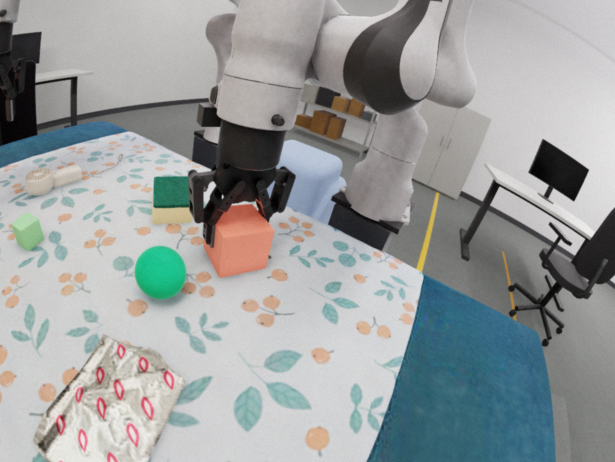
- I'm trying to tell which is farther from the camera, the beige mini fan at pixel x=32, y=179 or the silver foil packet at pixel x=119, y=392.
= beige mini fan
- I'm trying to tell which is farther from the camera, the point at x=339, y=417 or the point at x=347, y=327.
= point at x=347, y=327
- I'm trying to tell which is farther from the camera, the orange cube block at pixel x=254, y=238 or the green ball at pixel x=166, y=273.
= orange cube block
- I'm trying to tell which is farther from the camera, the point at x=102, y=422 or the small light green cube at pixel x=27, y=238.
= small light green cube at pixel x=27, y=238
